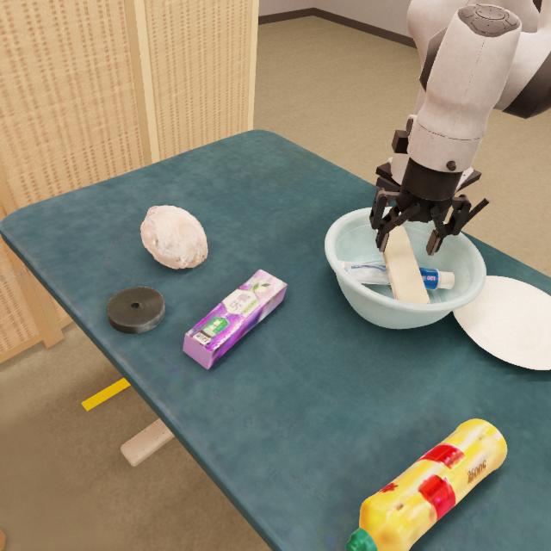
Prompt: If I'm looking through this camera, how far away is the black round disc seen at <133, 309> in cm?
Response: 70 cm

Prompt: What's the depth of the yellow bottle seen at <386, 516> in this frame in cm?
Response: 47 cm

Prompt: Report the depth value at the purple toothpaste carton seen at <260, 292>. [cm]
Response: 72 cm

